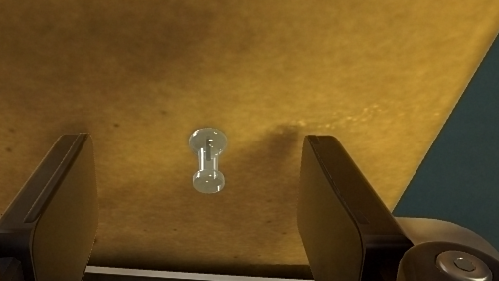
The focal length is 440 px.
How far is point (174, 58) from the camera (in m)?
0.088
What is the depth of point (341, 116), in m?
0.099
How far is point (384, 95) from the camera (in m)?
0.094
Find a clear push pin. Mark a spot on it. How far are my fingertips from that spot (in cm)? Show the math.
Where the fingertips would meet: pixel (198, 174), depth ≈ 9.5 cm
Clear push pin: pixel (205, 143), depth ≈ 9.9 cm
Ahead = object depth - fingertip depth = 9.9 - 9.5 = 0.4 cm
Right of the fingertips ≈ 0.2 cm
Down from the fingertips ≈ -0.6 cm
Total distance = √(ahead² + right² + down²) = √(0.4² + 0.2² + (-0.6)²) = 0.7 cm
